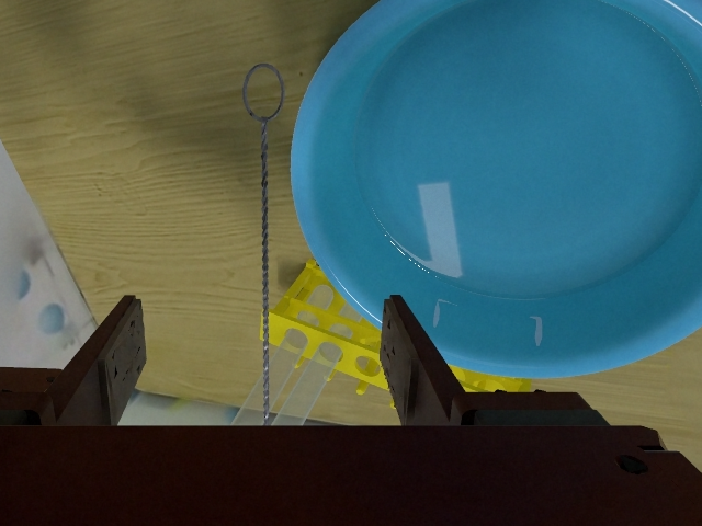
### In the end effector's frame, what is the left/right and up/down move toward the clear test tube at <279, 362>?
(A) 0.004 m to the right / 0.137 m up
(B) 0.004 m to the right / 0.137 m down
B

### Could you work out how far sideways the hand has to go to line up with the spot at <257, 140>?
0.015 m to the left

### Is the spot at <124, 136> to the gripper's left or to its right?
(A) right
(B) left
B

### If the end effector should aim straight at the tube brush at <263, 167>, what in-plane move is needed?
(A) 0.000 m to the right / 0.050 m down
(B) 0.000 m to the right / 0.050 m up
B

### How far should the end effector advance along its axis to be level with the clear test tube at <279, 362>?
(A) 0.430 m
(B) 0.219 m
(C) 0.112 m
B

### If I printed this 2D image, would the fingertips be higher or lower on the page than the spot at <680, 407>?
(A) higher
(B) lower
A

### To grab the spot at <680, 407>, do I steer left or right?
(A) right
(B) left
A

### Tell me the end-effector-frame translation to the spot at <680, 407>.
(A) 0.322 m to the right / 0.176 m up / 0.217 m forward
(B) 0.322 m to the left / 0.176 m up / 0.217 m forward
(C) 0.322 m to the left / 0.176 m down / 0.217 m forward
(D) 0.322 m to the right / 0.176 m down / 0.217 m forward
D

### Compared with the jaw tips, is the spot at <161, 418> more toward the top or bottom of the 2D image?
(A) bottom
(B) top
A

